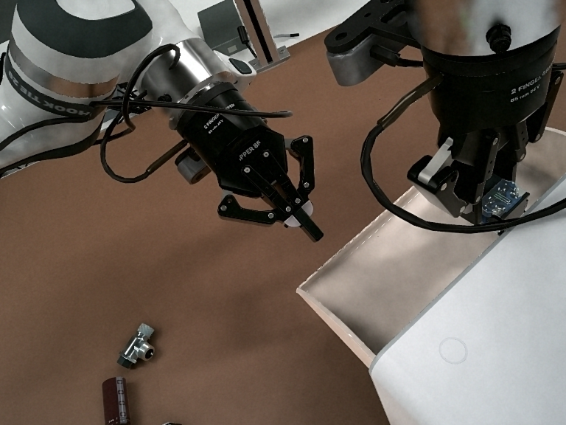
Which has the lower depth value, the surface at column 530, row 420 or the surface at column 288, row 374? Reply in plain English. Comparing how far the surface at column 530, row 420 and the surface at column 288, row 374 are from the camera, the nearer is the surface at column 530, row 420.
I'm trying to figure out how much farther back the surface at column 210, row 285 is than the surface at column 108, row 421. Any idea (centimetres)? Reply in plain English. Compared with the surface at column 108, row 421, the surface at column 210, row 285 is farther from the lens by 10.2 centimeters.
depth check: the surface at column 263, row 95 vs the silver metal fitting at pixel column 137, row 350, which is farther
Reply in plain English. Of the surface at column 263, row 95 and the silver metal fitting at pixel column 137, row 350, the one with the larger depth is the surface at column 263, row 95.
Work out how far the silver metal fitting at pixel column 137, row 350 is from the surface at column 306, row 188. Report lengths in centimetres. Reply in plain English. The silver metal fitting at pixel column 137, row 350 and the surface at column 306, row 188 sit about 33.9 centimeters from each other.
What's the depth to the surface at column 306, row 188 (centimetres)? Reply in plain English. Relative to the camera, the surface at column 306, row 188 sits at a depth of 47.1 centimeters.
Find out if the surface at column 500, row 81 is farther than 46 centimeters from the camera No
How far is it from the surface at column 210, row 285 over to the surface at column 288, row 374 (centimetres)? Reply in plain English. The vector from the surface at column 210, row 285 to the surface at column 288, row 374 has a length of 18.0 centimeters.
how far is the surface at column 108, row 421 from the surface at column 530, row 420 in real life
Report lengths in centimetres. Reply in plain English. The direct distance between the surface at column 530, row 420 and the surface at column 108, row 421 works out to 50.8 centimeters.
